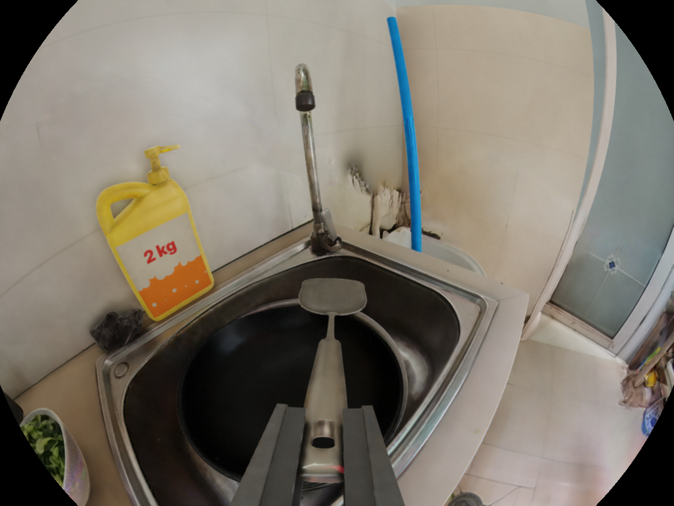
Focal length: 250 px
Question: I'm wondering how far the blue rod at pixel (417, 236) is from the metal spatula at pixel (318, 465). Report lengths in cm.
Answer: 52.3 cm.

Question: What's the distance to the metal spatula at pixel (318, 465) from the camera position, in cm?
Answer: 5.8 cm.

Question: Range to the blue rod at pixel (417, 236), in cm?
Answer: 53.6 cm.

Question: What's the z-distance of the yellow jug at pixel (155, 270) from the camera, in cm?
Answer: 31.4 cm.

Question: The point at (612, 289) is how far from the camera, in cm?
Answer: 67.4 cm.

